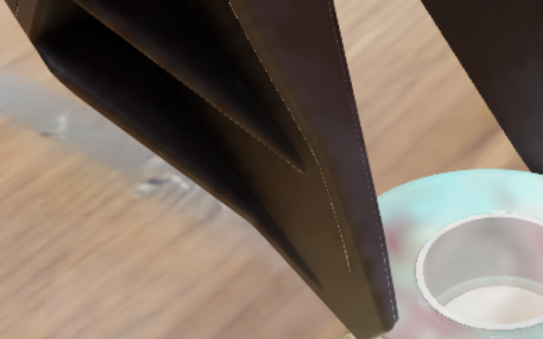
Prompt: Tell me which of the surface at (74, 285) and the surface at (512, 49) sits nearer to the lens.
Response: surface at (512, 49)

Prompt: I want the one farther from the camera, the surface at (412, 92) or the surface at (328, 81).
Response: surface at (412, 92)

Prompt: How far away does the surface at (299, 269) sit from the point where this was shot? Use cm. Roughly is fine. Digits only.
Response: 18

